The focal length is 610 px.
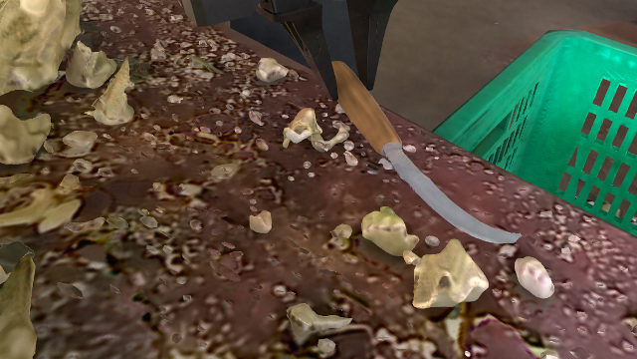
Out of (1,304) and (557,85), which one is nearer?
(1,304)

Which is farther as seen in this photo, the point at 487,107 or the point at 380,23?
the point at 487,107

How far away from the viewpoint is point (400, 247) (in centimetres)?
33.5

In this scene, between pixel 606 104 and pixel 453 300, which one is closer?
pixel 453 300

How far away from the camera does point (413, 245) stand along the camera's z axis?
1.101ft

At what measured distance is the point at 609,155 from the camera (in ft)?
2.102

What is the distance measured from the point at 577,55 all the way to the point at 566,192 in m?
0.164

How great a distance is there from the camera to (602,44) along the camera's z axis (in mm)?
593

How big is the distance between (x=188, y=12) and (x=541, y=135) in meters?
0.451

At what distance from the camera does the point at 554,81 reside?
2.080ft

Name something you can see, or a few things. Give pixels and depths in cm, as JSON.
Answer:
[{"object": "curved steel knife", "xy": [350, 93], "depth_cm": 40.6}, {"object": "small floret", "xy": [394, 236], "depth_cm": 33.1}, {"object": "green plastic basket", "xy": [538, 155], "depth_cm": 69.3}, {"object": "small vegetable scrap", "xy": [529, 274], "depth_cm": 32.0}]

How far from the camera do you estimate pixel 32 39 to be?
1.300 feet

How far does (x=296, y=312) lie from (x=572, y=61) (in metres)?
0.455

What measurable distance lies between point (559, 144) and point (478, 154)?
17.6 cm

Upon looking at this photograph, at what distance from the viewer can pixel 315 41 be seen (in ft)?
1.256

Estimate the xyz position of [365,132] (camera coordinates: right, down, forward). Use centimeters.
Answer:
(3.0, -3.0, 38.4)

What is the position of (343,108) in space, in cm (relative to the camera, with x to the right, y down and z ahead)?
(1.7, -4.7, 40.6)

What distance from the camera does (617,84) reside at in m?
0.601
